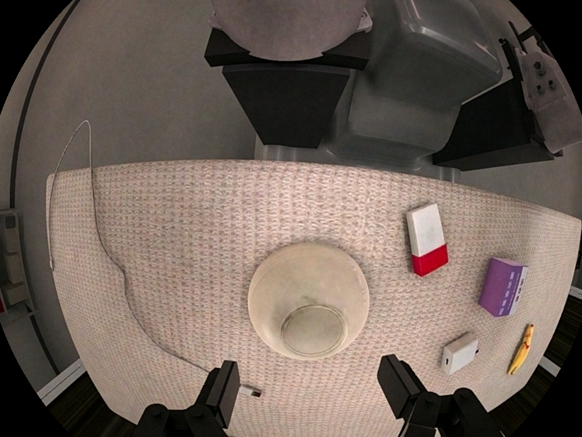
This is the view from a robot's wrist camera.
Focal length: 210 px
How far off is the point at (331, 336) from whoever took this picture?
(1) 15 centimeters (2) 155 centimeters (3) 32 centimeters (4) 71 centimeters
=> 1
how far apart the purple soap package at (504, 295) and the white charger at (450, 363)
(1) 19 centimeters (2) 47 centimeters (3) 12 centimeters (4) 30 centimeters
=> 3
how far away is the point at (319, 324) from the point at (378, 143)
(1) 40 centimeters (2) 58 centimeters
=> 1
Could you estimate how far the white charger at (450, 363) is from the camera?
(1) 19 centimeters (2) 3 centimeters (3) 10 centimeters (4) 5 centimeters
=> 1
